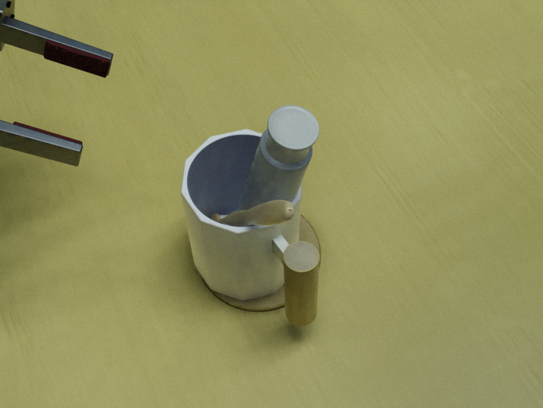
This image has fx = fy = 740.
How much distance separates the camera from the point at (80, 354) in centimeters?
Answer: The point at (80, 354) sits about 54.7 cm away.
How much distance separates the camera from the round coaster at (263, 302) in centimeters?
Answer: The round coaster at (263, 302) sits about 56.4 cm away.
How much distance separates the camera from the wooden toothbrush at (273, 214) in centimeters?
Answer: The wooden toothbrush at (273, 214) sits about 41.9 cm away.
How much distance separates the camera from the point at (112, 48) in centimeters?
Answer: The point at (112, 48) sits about 70.8 cm away.
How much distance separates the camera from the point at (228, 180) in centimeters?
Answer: The point at (228, 180) sits about 56.2 cm away.
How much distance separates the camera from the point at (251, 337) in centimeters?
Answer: The point at (251, 337) sits about 55.4 cm away.
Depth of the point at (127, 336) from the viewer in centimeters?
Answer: That's 55.5 cm.
